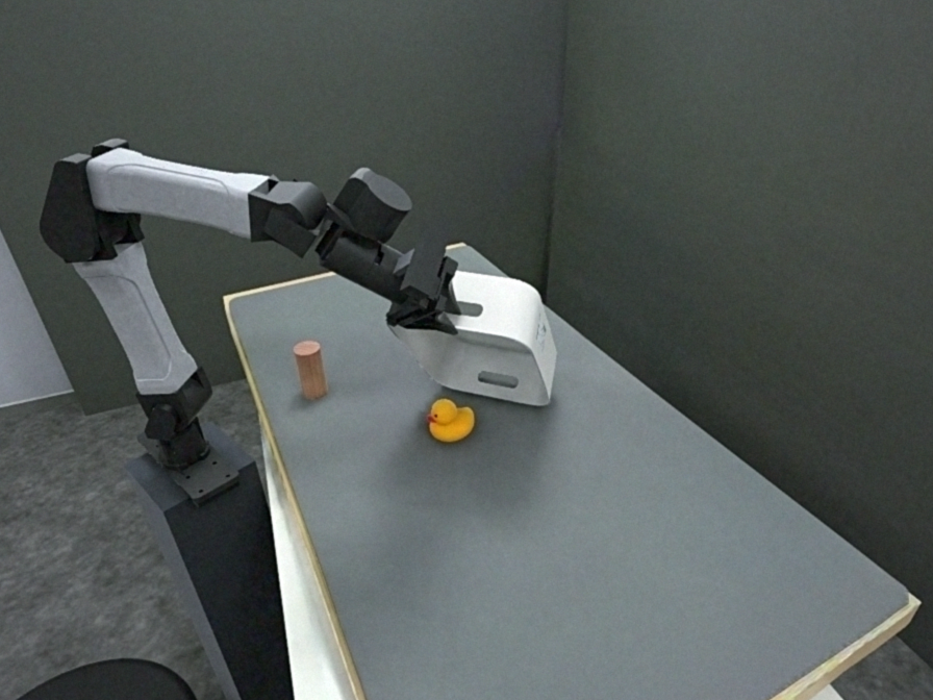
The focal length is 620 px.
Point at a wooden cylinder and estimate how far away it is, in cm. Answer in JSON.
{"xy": [311, 360], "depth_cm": 103.3}
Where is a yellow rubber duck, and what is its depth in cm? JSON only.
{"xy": [445, 410], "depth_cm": 95.1}
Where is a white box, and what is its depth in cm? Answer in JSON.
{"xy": [518, 339], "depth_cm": 80.7}
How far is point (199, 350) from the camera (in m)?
2.320
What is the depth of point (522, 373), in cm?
107.6
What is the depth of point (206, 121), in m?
1.963
